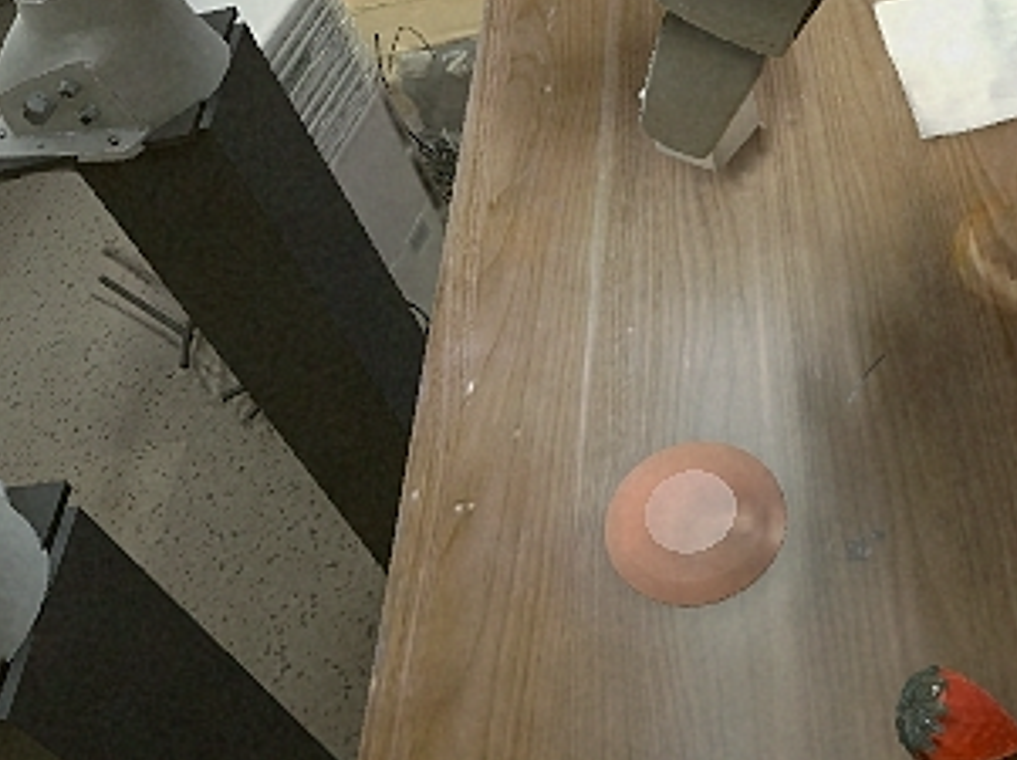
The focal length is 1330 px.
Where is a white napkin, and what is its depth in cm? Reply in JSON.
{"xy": [1008, 72], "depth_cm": 86.8}
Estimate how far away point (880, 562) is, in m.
0.667
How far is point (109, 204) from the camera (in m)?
1.184
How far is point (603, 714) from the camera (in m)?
0.656
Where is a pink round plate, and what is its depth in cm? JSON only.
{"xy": [690, 538], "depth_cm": 69.5}
